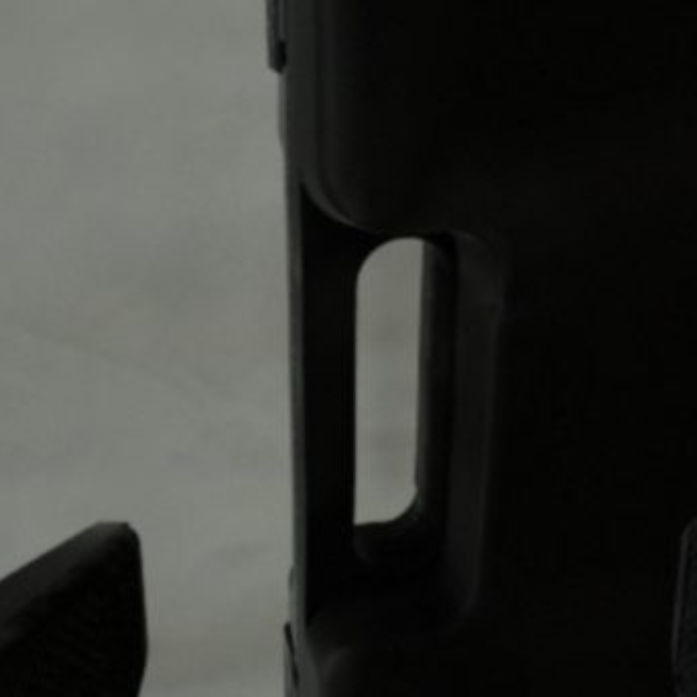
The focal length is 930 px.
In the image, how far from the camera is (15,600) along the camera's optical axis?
9.6 centimetres

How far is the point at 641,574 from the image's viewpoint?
24.7 centimetres

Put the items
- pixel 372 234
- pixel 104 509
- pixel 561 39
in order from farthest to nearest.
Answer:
1. pixel 104 509
2. pixel 372 234
3. pixel 561 39

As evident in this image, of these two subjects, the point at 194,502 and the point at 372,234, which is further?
the point at 194,502

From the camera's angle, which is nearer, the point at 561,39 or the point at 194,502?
the point at 561,39

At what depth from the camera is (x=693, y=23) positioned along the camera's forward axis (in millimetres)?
193

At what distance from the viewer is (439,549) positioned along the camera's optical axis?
9.88 inches

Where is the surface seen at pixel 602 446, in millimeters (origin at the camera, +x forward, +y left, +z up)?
(228, -63, -24)

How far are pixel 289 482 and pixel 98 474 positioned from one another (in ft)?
0.379

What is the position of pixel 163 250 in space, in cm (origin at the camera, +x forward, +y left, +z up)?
(53.1, 10.4, 5.5)

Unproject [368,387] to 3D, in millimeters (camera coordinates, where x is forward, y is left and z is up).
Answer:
(586, -13, -24)

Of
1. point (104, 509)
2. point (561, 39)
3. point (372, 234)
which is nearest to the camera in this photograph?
point (561, 39)

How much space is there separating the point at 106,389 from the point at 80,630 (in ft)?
1.513

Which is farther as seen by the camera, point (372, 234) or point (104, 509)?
point (104, 509)

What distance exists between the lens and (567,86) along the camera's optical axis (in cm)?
19.1

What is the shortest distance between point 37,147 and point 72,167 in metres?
0.020

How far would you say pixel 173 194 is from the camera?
522mm

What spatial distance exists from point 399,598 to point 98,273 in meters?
0.336

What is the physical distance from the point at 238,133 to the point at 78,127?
84 mm

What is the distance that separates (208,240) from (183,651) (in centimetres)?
26.8

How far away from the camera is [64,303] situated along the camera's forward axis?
1.730 ft

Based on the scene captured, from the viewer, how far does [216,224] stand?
532 mm

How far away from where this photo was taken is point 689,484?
0.239m
